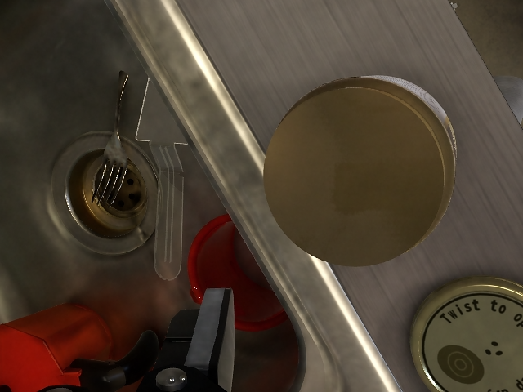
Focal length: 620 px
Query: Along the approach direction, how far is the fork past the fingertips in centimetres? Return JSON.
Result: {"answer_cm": 38.5}
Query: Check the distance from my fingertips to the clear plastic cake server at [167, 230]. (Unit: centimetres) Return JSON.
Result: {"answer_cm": 40.3}
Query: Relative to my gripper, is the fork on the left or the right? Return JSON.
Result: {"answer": "left"}
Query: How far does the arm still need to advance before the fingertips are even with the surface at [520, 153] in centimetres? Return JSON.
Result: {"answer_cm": 13.3}
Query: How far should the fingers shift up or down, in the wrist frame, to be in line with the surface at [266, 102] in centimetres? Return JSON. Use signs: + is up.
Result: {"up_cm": 2.8}
